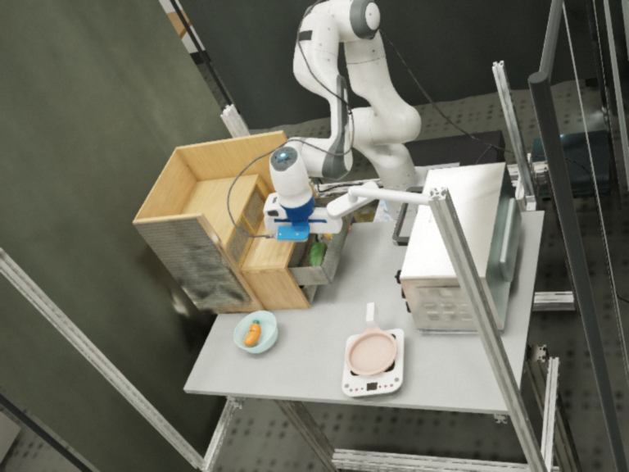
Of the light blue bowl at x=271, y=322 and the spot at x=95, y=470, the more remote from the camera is the spot at x=95, y=470.
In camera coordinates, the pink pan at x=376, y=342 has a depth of 1.81 metres.
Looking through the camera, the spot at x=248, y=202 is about 2.06 metres away.
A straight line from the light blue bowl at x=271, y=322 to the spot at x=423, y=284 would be 0.53 metres long.
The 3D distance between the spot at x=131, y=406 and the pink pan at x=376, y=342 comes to 0.75 metres.
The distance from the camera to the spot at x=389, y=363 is 1.73 metres.
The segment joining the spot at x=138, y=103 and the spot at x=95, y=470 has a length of 1.72 metres.
